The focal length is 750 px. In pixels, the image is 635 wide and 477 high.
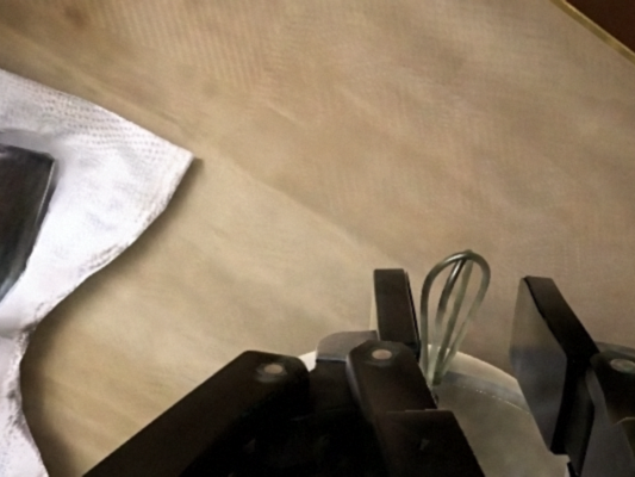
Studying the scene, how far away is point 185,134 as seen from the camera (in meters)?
0.228

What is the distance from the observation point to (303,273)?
0.817ft

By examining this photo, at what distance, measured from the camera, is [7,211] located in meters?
0.232

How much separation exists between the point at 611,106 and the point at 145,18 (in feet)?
0.449

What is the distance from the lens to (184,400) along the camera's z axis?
0.367 feet

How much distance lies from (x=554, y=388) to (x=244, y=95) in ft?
0.413

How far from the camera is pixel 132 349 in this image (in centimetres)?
26.6

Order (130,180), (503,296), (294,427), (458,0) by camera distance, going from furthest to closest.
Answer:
(503,296) → (130,180) → (458,0) → (294,427)

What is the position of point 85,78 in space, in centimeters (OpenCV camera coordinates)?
(-6.8, -4.7, 22.1)

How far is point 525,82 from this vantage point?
0.712 ft

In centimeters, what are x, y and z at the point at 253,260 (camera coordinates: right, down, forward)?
(-2.1, 0.7, 24.7)

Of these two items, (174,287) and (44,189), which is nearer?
(44,189)

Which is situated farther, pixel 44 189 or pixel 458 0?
pixel 44 189

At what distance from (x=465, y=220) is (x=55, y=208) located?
0.129 metres

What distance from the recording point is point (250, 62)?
21.7 cm

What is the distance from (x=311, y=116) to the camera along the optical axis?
224mm

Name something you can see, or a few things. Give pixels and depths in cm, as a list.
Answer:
- slim metallic utensil [434, 379]: 19.5 cm
